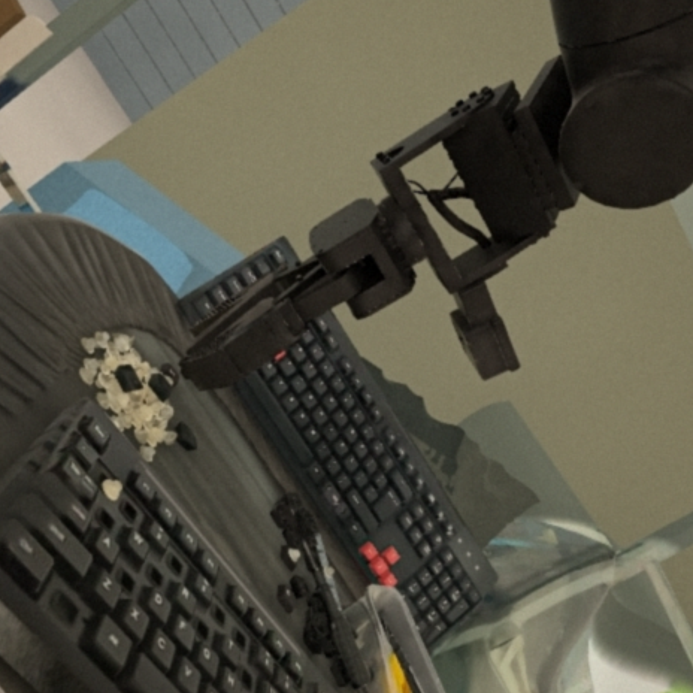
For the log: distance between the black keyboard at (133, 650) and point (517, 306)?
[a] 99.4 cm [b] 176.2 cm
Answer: [a]
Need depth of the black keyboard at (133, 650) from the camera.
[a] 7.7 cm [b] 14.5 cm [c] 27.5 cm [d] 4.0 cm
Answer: [c]
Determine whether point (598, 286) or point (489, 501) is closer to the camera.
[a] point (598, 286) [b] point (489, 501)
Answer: [b]
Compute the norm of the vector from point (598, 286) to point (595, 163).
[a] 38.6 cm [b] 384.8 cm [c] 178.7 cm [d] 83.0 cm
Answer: [d]
